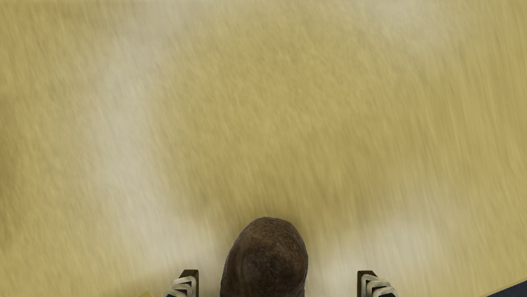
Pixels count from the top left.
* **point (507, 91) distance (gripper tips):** 16.7 cm
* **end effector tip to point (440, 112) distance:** 13.2 cm
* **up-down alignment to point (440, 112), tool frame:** up by 8.9 cm
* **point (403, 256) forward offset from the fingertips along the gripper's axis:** 1.5 cm
